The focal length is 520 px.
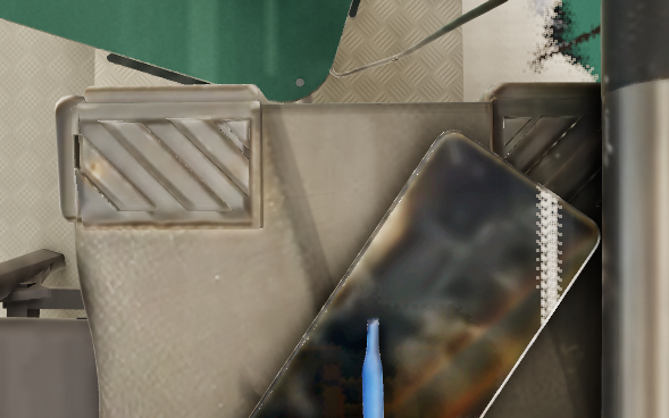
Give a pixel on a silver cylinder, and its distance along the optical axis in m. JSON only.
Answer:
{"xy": [667, 185], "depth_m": 0.162}

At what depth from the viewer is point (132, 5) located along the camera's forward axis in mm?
701

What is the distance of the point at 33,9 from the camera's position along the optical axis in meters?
0.707

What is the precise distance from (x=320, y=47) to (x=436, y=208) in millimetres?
537

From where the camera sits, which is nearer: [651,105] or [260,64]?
[651,105]

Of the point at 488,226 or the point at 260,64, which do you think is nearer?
the point at 488,226

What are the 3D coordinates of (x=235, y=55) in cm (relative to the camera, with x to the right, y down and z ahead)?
(-12.8, -20.0, 69.3)

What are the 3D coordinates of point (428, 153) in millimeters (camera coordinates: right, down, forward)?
(36, -21, 198)

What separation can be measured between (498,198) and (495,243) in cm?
1.7

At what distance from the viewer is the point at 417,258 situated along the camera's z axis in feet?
0.647

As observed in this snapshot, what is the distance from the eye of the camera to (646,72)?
0.166 meters

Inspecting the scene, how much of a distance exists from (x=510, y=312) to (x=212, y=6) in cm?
62.7

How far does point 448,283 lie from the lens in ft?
0.644

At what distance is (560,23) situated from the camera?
341mm

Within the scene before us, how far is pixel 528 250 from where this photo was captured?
0.640 feet

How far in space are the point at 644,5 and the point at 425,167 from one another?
89 mm

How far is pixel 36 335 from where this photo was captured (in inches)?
19.96

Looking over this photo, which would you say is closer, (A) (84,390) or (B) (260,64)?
(A) (84,390)
